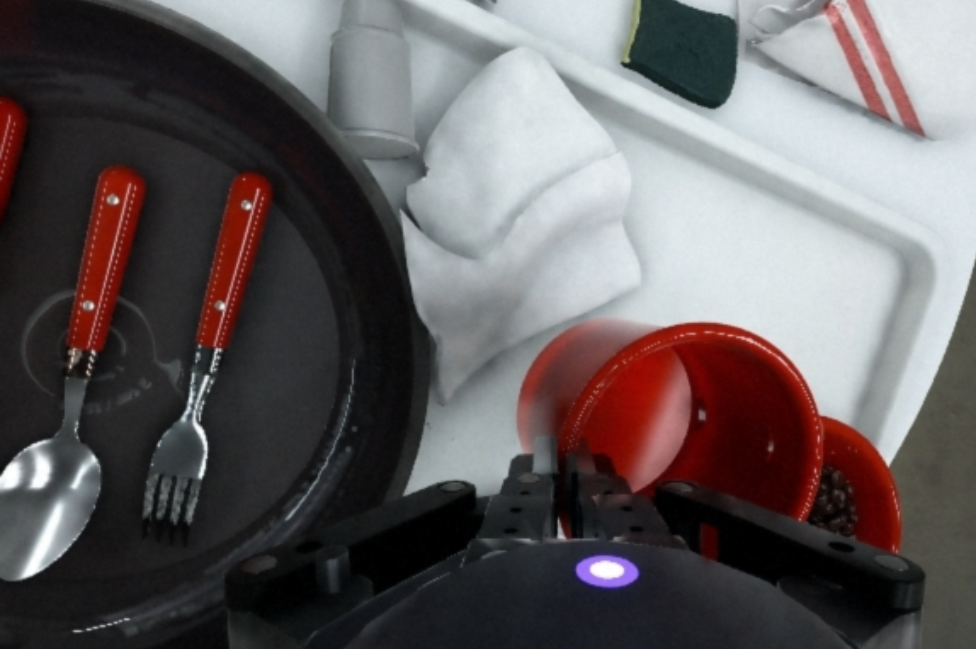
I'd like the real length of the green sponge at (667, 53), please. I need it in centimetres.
6.8 centimetres
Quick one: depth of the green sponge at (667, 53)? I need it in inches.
14.1 inches
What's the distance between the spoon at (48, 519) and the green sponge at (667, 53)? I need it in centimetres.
39.7 centimetres
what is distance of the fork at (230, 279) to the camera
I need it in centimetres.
30.1 centimetres
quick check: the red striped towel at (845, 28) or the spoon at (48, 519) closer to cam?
the spoon
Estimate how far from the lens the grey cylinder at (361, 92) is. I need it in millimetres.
286 millimetres
